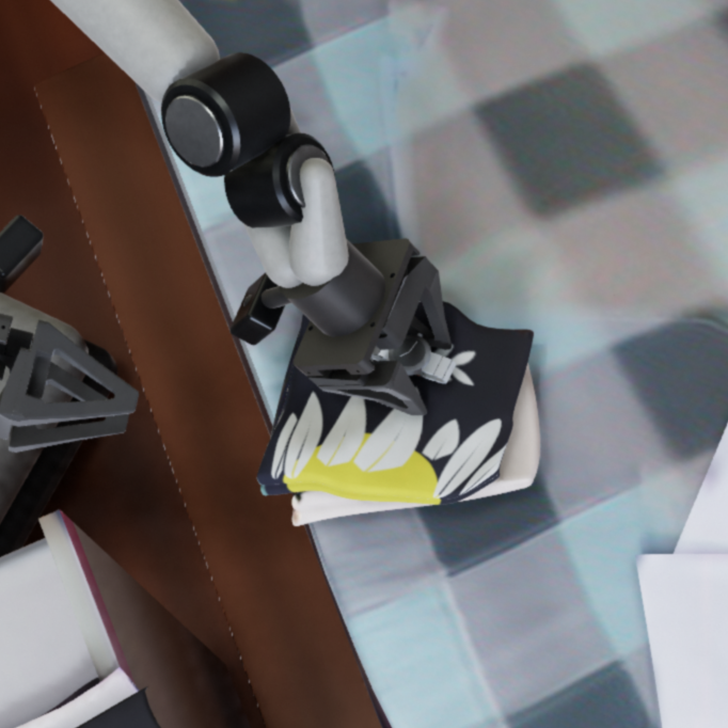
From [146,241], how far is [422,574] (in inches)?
27.48

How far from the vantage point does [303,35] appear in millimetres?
1350

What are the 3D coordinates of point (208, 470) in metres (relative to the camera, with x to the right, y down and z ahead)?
(-0.160, 0.109, 1.684)

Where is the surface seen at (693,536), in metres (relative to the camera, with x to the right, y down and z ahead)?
(0.241, 0.126, 1.183)

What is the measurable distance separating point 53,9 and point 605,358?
3.735ft

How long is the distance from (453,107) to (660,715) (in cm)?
50.6

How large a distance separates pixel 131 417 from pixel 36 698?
0.848 m

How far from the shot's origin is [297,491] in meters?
1.174

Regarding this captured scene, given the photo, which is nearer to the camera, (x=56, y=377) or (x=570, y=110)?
(x=56, y=377)

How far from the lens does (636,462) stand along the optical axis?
120.8cm

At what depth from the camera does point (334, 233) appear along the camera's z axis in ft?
3.469

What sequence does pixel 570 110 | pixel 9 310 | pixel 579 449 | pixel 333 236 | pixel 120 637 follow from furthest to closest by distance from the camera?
pixel 9 310
pixel 570 110
pixel 579 449
pixel 120 637
pixel 333 236

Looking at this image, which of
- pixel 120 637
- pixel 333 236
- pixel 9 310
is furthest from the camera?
pixel 9 310

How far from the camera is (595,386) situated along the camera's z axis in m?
1.234

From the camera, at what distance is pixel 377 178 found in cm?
130.5

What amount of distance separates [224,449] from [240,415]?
0.040m

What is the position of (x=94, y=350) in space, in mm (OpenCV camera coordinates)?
(-302, -15, 1845)

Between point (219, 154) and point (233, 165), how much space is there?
0.012 m

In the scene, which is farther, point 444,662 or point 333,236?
point 444,662

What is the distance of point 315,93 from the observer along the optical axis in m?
1.333

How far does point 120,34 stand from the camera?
1022 millimetres

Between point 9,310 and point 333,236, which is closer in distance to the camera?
point 333,236

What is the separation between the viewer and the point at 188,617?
1.849 metres
